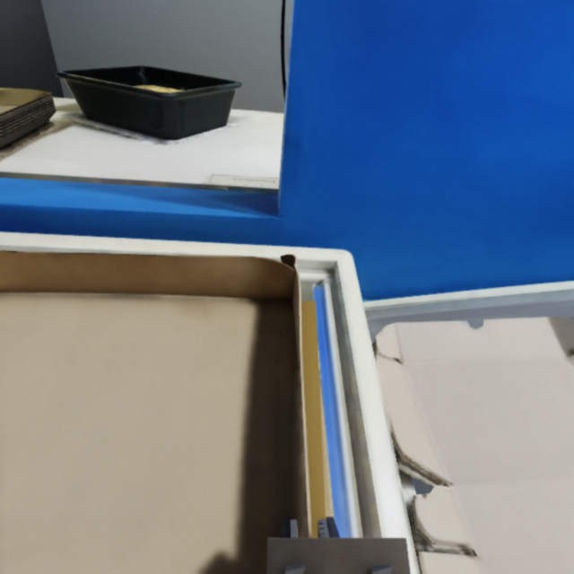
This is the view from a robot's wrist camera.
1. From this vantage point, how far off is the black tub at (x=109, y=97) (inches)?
It's about 36.3in away.
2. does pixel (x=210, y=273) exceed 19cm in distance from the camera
Yes
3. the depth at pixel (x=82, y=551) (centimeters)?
Close to 20.3cm.
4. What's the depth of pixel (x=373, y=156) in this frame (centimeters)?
The depth is 52.7cm.
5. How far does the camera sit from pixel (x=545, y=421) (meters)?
I'd estimate 0.441m.
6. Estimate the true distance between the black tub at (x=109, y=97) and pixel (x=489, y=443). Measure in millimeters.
Looks like 1017mm.
